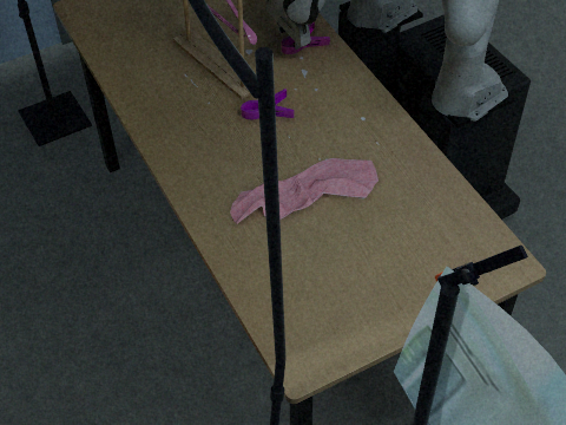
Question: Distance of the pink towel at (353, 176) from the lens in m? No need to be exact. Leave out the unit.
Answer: 2.4

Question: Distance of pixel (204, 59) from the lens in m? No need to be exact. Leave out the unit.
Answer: 2.7

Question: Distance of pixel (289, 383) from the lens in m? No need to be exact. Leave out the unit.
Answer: 2.0

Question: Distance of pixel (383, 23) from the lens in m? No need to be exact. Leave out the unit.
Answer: 2.8

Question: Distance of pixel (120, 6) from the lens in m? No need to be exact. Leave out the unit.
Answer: 2.9

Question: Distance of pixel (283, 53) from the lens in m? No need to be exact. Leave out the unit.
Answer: 2.7

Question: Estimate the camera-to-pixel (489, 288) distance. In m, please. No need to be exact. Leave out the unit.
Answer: 2.2

